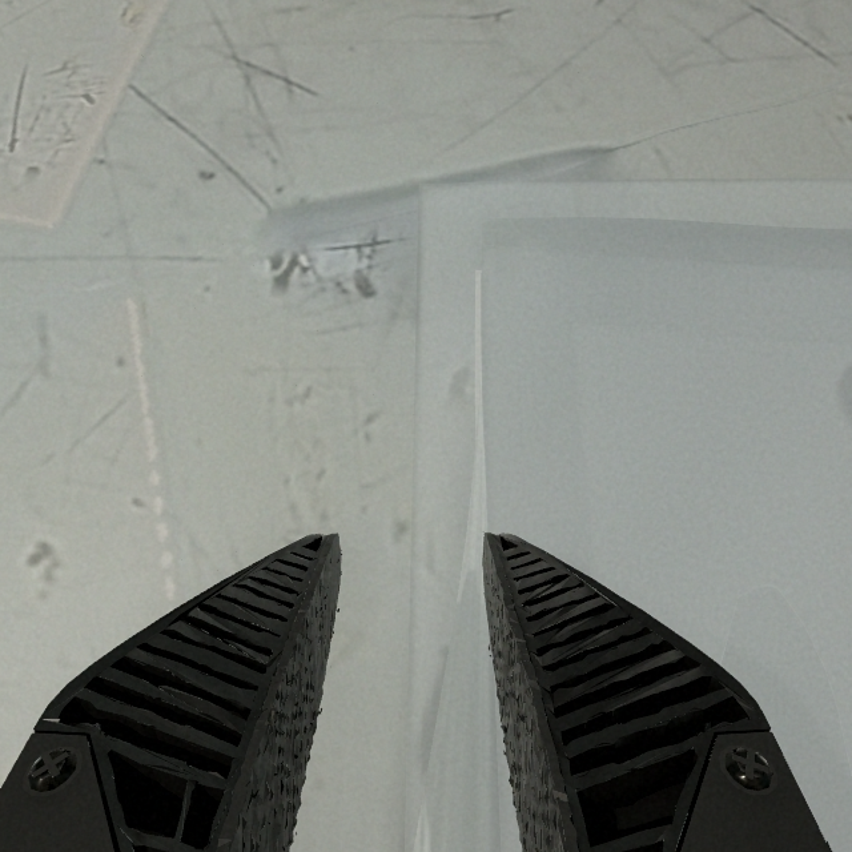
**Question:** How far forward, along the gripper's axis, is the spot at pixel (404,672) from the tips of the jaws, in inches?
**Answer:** The axial distance from the jaws to the spot at pixel (404,672) is 0.8 inches.

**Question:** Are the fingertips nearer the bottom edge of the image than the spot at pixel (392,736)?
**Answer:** No.

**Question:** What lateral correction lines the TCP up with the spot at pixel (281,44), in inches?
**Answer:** Lining my fingers up with the spot at pixel (281,44) takes a sideways move of 2.1 inches left.

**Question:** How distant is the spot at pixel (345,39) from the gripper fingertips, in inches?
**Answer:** The distance separating the spot at pixel (345,39) from the fingertips is 8.6 inches.

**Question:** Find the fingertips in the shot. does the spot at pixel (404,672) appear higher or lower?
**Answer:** The spot at pixel (404,672) is lower in the shot.

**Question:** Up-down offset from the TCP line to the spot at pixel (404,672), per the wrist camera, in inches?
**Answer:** The gripper-frame vertical offset from the gripper line to the spot at pixel (404,672) comes out to 2.2 inches down.

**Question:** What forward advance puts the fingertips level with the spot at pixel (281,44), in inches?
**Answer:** Measured along the approach axis, the fingertips are short of the spot at pixel (281,44) by 7.7 inches.

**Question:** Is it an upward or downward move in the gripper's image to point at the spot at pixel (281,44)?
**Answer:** To be aimed dead at the spot at pixel (281,44), I should move in my camera view up.

